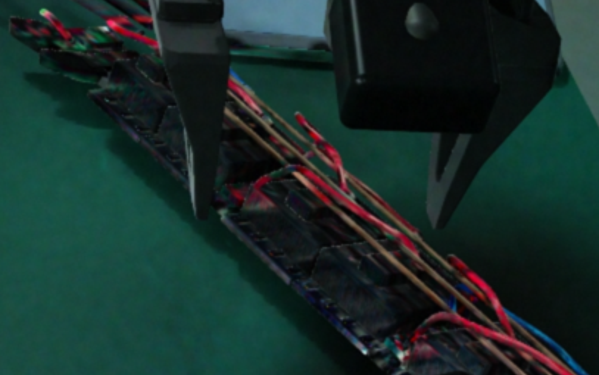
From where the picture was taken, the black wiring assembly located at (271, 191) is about 87 centimeters away.
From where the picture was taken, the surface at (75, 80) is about 96 centimeters away.
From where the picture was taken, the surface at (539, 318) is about 87 centimeters away.
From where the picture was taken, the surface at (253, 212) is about 87 centimeters away.
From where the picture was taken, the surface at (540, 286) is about 89 centimeters away.
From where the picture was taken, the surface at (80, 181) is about 91 centimeters away.
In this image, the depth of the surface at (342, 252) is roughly 85 centimeters.
